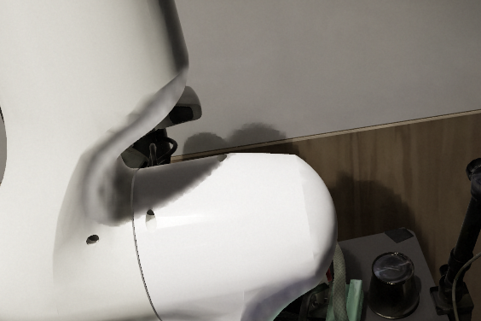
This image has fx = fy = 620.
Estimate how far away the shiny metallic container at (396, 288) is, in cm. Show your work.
Physical size: about 9.1 cm
Edges: (393, 252), (393, 319)
Size in pixels = 319 - 252 = 67 px
Distance = focal length * physical size / size in pixels = 620 * 9.1 / 67 = 84.2 cm
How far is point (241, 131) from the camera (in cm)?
120.3
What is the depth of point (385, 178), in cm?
132.9
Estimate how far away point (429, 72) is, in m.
1.143
